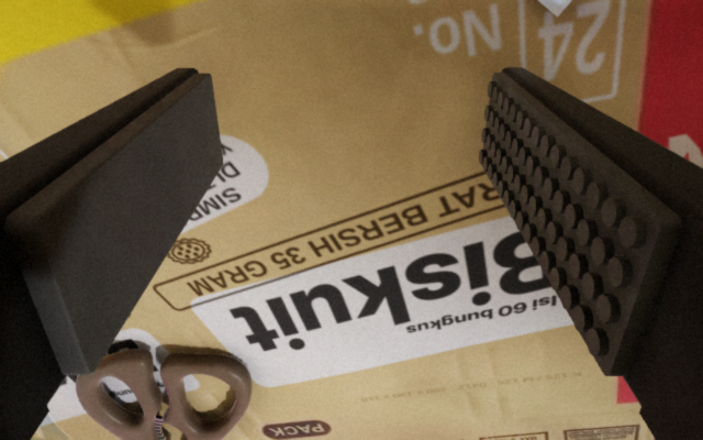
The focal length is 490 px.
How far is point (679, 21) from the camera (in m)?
0.118
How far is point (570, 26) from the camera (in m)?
0.121
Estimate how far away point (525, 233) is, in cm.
7.7
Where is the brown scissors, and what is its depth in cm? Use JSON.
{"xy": [137, 375], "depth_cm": 22.2}
